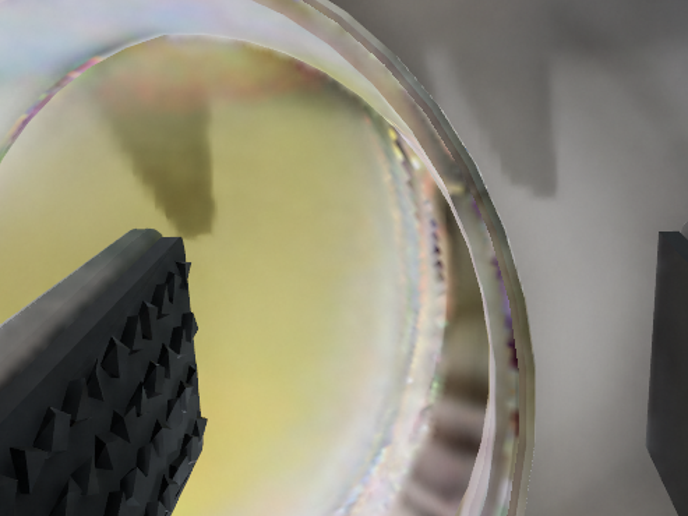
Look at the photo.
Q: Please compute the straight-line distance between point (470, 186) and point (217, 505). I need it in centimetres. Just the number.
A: 6.8
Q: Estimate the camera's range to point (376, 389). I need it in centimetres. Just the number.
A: 12.5
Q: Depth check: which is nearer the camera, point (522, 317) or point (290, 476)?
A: point (522, 317)
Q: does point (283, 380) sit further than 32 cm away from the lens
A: Nope.
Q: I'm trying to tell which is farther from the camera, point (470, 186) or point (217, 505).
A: point (217, 505)
